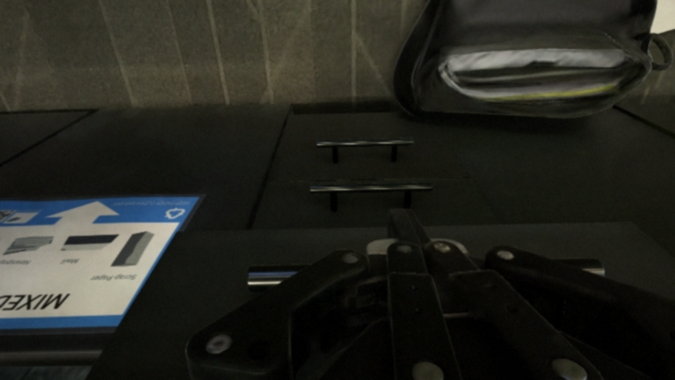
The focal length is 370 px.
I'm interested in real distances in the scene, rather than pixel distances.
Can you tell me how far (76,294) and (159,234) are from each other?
0.102 meters

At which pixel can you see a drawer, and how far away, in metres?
(308, 138), 0.692 metres

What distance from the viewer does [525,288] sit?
116 millimetres

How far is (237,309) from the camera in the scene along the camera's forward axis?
0.302 feet

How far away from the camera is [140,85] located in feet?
2.866

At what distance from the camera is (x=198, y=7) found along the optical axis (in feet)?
2.581

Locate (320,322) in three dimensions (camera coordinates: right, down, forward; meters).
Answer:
(-0.005, 0.042, 0.116)

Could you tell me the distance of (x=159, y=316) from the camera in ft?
0.609

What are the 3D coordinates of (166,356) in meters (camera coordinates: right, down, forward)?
(-0.077, 0.075, 0.166)

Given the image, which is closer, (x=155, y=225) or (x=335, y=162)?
(x=155, y=225)

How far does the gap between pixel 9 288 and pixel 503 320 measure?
0.473m

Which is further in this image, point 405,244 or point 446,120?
point 446,120

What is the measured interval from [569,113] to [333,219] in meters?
0.461

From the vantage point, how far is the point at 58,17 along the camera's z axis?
0.797 metres

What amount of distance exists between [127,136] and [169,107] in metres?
0.180

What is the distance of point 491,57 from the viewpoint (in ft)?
2.094

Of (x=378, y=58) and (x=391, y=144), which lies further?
(x=378, y=58)

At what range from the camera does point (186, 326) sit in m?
0.180
